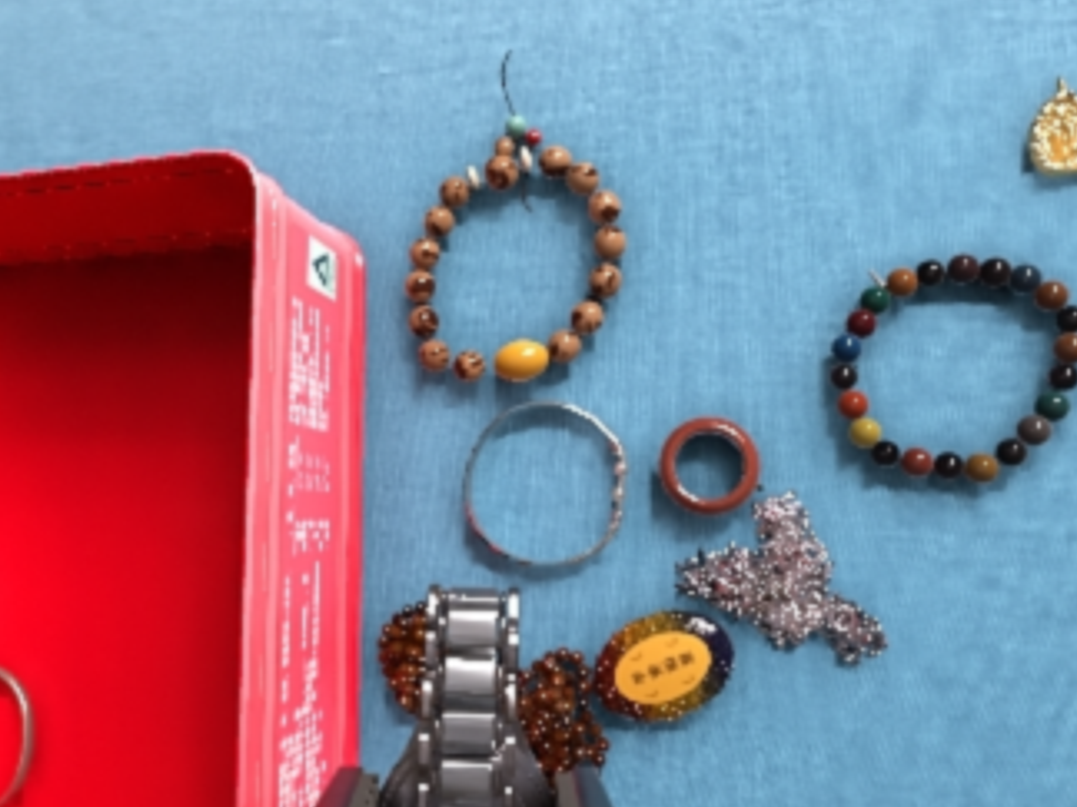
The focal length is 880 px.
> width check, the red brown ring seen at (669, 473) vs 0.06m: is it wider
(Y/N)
N
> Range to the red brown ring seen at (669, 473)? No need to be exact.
0.25m from the camera.
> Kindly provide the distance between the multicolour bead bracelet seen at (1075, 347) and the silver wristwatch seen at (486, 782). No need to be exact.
Roughly 0.20m.
